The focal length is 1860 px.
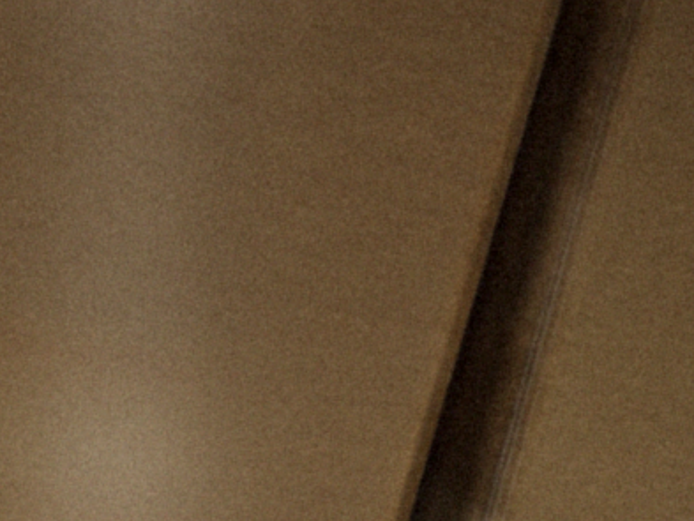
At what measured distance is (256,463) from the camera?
0.887 feet

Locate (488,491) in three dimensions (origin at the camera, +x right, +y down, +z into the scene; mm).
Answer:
(22, 36, 291)

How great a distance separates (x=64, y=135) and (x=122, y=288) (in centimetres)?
2.3

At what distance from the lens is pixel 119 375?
258 mm

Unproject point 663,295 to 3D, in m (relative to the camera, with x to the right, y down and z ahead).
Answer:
(0.050, 0.006, 0.294)

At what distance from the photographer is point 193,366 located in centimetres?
26.2

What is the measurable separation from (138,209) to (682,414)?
101 mm

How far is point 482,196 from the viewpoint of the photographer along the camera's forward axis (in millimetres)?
274

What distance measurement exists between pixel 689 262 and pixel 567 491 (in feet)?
0.14

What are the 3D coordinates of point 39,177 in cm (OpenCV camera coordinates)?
(-4.0, -1.1, 24.5)

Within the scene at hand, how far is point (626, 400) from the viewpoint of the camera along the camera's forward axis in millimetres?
296

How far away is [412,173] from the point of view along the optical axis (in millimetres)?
268

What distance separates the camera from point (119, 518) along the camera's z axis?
0.865 feet

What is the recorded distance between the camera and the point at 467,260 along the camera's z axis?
0.28 meters

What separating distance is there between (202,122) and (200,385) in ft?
0.12

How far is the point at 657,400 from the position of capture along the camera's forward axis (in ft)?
0.98
